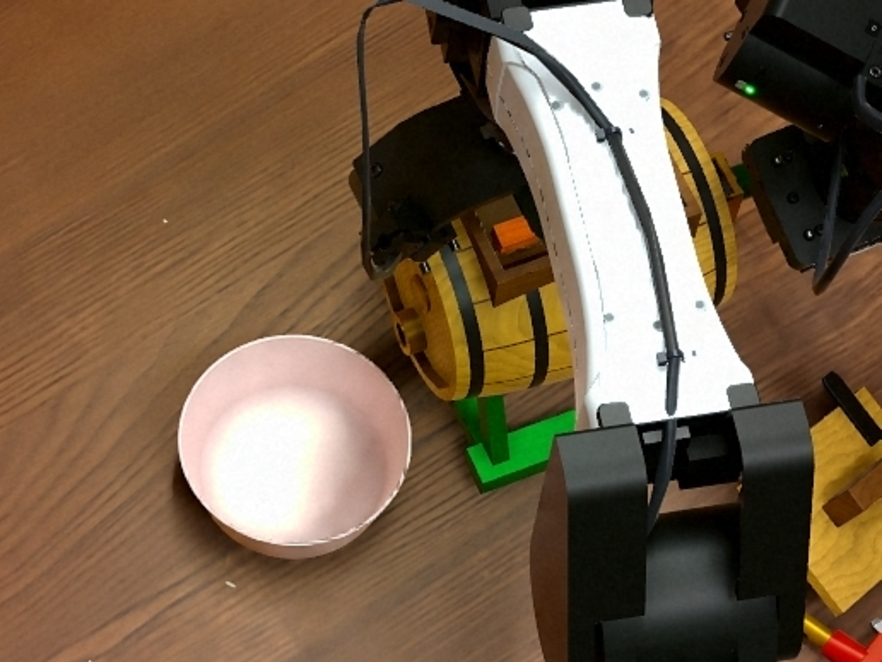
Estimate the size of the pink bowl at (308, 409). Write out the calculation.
True span ≈ 11.6 cm
Opposite edges: (214, 362), (372, 520)
Span in pixels = √((372 - 214)² + (520 - 362)²) = 223 px
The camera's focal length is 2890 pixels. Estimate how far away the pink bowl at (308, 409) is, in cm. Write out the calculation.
Distance = focal length × true span / span in pixels = 2890 × 11.6 / 223 = 150.3 cm
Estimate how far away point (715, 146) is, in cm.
162.2
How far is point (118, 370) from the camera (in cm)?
154.6
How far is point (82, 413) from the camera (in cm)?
153.4
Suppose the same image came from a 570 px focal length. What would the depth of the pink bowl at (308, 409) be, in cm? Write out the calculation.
Distance = focal length × true span / span in pixels = 570 × 11.6 / 223 = 29.7 cm
